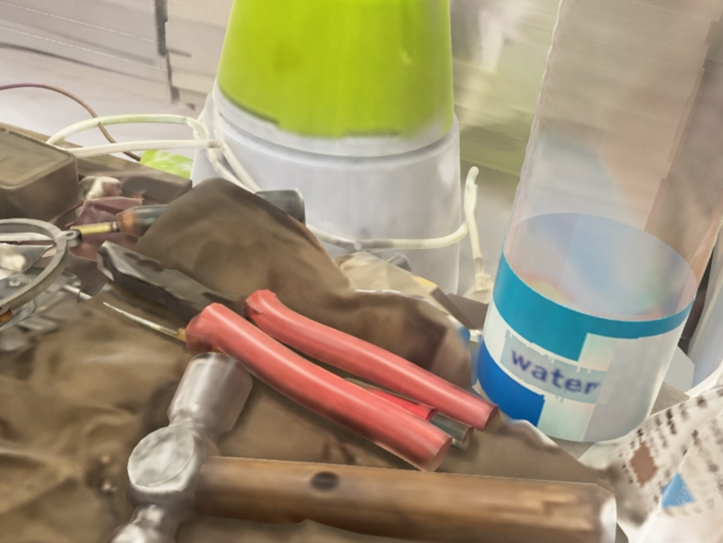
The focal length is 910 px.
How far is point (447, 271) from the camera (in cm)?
61.0
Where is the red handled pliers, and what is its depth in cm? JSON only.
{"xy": [369, 412], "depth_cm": 35.4}
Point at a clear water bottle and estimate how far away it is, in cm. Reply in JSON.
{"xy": [635, 194], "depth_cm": 31.7}
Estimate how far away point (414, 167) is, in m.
0.543
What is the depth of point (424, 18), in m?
0.512
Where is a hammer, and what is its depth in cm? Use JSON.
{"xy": [339, 497], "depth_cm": 33.1}
